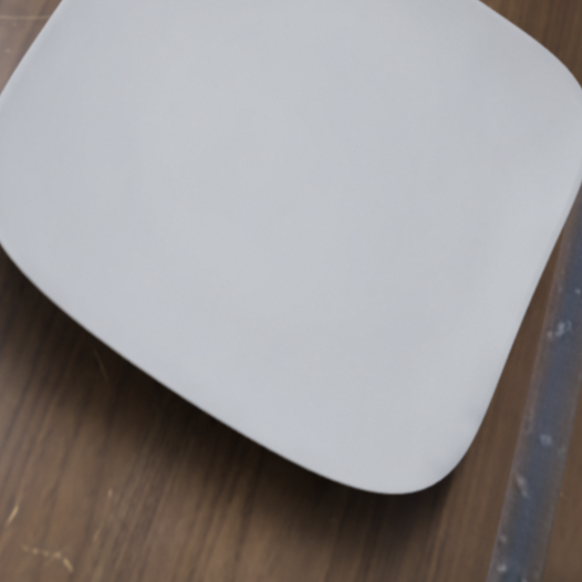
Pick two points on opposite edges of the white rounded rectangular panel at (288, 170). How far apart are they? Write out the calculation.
Actual span ≈ 21.1 cm
Endpoints: (45, 24), (525, 312)
Span in pixels = √((525 − 45)² + (312 − 24)²) = 560 px
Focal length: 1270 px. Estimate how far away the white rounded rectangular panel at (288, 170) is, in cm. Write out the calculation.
Distance = focal length × actual span / span in pixels = 1270 × 21.1 / 560 = 47.9 cm
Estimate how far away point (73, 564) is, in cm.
44.7
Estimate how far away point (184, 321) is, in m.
0.44
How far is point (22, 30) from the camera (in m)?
0.52
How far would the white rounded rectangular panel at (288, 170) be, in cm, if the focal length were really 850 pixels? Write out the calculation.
Distance = focal length × actual span / span in pixels = 850 × 21.1 / 560 = 32.0 cm
